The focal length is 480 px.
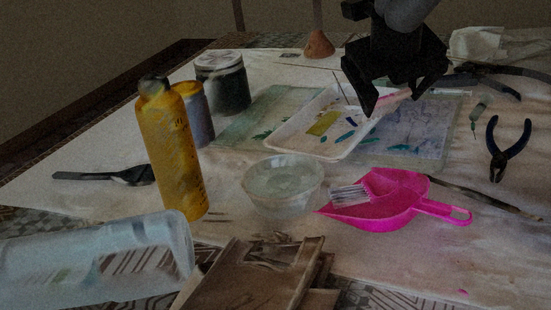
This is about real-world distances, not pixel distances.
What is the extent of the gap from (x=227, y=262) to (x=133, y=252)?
10.2cm

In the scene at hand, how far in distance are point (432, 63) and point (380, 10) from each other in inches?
3.69

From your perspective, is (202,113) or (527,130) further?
(202,113)

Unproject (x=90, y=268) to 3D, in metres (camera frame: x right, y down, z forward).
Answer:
(-0.196, 0.120, 0.508)

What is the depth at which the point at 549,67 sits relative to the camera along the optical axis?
953 mm

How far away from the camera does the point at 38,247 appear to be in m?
0.52

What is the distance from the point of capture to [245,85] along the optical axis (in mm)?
952

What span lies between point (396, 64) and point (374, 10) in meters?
0.07

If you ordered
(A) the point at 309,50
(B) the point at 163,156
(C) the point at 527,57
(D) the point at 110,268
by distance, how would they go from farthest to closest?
(A) the point at 309,50 > (C) the point at 527,57 > (B) the point at 163,156 > (D) the point at 110,268

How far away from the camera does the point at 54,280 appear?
1.663ft

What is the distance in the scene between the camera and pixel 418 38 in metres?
0.53

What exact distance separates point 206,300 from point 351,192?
27.0cm

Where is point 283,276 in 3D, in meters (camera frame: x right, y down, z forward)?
(0.009, 0.129, 0.510)

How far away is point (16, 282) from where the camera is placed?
50.7 centimetres

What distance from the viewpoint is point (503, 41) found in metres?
1.11

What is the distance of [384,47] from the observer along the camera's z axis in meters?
0.53

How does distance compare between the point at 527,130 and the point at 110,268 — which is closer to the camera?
the point at 110,268
